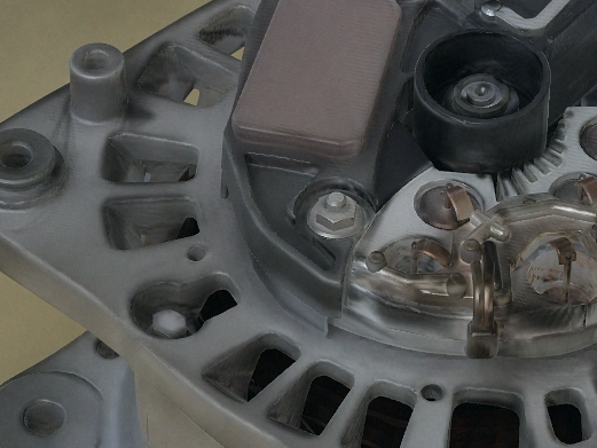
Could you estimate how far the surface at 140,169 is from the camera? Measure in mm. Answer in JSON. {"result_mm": 553}
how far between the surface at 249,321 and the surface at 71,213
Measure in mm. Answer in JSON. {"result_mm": 44}
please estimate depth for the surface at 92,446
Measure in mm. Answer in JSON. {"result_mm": 592}
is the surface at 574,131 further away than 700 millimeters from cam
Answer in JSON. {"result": false}
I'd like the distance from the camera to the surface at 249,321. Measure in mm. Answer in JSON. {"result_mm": 517}
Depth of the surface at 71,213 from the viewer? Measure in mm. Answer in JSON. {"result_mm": 533}
